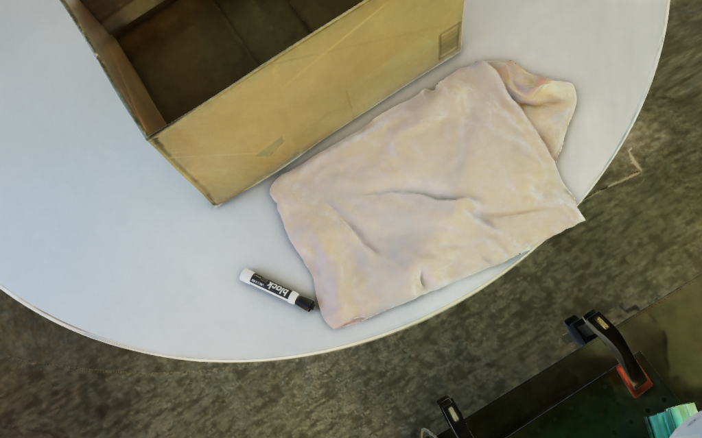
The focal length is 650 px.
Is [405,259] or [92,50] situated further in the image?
[405,259]

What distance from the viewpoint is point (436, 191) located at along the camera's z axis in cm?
96.1

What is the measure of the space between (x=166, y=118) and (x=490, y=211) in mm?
536

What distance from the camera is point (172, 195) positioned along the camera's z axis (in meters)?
1.019

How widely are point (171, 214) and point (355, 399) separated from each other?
784 millimetres

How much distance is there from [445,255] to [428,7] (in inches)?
13.44

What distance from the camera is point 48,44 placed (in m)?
1.134

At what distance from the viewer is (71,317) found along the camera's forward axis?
979mm

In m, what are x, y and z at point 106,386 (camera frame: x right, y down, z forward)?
(-0.630, 0.432, 1.665)

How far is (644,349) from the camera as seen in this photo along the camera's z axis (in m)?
0.849

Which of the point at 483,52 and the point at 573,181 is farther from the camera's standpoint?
the point at 483,52

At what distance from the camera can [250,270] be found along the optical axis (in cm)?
96.7

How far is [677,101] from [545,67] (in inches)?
35.43

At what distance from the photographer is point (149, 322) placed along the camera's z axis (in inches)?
37.88

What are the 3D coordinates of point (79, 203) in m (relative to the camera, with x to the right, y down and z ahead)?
(-0.433, -0.025, 1.035)

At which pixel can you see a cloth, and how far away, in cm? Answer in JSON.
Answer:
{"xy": [418, 161], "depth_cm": 97.7}

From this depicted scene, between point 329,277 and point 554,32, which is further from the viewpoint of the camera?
point 554,32

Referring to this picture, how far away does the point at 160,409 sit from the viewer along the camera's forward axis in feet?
5.352
